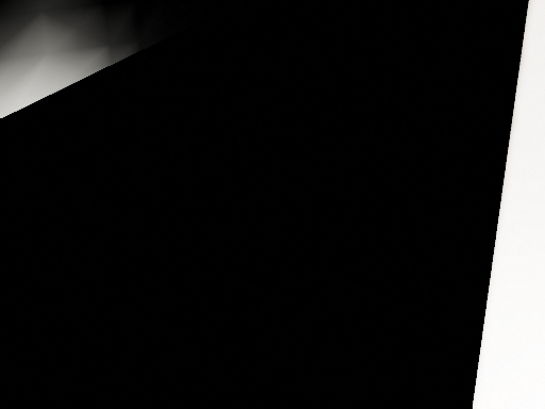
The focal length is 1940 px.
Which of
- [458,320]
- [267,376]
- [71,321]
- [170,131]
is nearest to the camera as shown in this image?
[170,131]

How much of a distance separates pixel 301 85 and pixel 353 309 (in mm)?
835

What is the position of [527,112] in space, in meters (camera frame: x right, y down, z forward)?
(0.530, -0.191, 4.027)

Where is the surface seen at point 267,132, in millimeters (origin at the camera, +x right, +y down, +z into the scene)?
(-9, -131, 3526)

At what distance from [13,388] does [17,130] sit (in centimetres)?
62.5

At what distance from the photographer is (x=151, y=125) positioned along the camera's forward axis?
3308mm

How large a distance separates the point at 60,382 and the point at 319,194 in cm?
61.9

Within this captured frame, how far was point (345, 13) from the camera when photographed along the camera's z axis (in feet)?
11.183

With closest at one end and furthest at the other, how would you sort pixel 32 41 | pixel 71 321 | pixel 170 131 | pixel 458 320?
pixel 32 41, pixel 170 131, pixel 71 321, pixel 458 320

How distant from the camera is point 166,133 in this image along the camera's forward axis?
334.9cm

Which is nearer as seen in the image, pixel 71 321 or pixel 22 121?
pixel 22 121

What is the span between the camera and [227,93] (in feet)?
11.056

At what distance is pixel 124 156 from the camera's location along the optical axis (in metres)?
3.323

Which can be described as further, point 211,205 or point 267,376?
point 267,376

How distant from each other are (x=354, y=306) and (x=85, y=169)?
1.055 metres

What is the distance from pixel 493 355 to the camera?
187.57 inches

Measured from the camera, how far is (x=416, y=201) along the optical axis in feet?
13.182

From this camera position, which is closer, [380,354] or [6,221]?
[6,221]

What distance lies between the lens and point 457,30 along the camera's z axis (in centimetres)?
365.5

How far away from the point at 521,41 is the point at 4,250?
1.144 meters

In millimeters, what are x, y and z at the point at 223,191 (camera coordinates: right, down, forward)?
(-91, -25, 3574)

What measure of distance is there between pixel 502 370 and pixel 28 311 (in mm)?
1728

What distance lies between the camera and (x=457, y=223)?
13.727 feet
